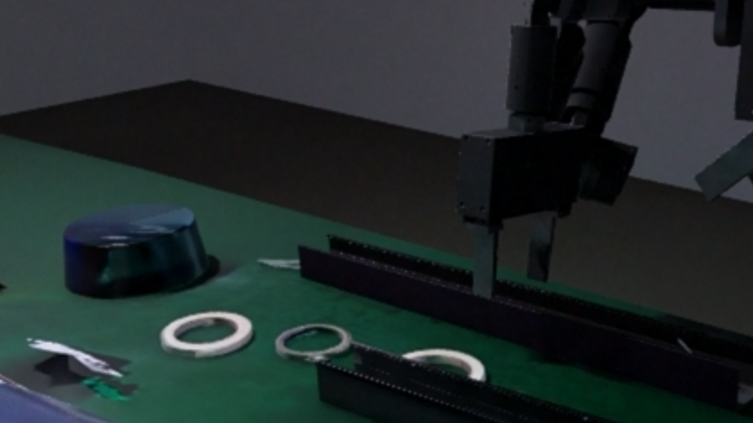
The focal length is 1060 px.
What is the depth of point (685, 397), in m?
1.03
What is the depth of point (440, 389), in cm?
103.5
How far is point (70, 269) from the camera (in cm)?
143.6
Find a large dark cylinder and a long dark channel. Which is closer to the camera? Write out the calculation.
Large dark cylinder: at (113, 253), depth ~ 139.1 cm
Long dark channel: at (549, 321), depth ~ 112.4 cm
Depths: 112.4 < 139.1
Closer to the camera: long dark channel
